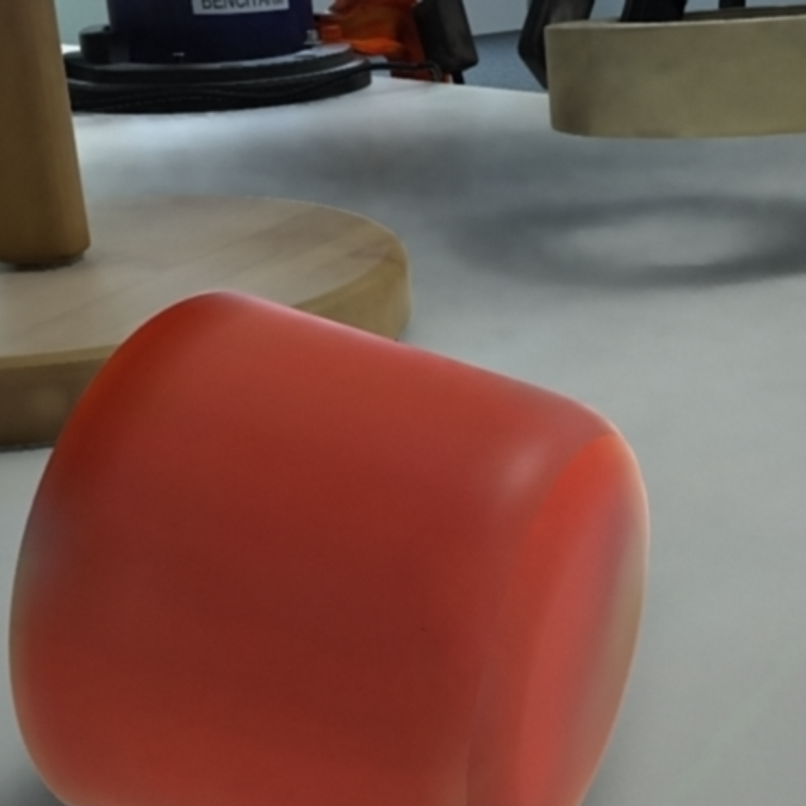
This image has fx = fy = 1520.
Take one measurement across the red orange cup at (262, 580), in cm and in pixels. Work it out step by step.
Real size ≈ 6.2 cm
Endpoints: (26, 521), (630, 672)
Apparent size = √((630 − 26)² + (672 − 521)²) = 623 px
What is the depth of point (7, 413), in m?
0.280
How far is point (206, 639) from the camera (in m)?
0.132
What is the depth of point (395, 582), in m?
0.128
